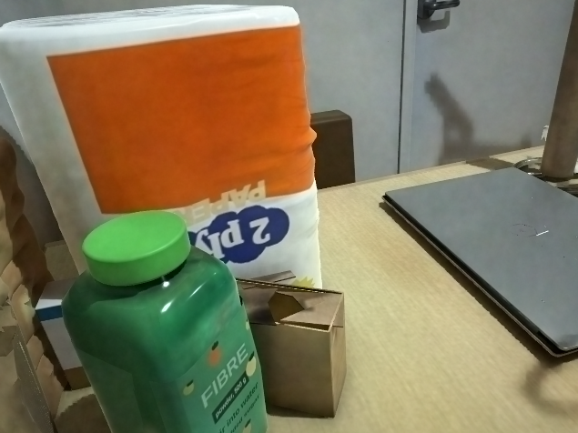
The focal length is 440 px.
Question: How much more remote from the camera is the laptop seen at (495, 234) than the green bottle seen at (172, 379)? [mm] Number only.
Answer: 296

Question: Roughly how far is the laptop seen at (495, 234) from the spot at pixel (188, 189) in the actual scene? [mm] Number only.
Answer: 381

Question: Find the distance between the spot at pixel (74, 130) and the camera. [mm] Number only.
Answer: 288

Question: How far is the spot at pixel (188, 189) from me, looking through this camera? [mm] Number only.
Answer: 337

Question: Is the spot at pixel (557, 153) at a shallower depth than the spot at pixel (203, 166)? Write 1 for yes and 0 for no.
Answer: 0

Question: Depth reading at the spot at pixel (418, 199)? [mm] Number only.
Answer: 626

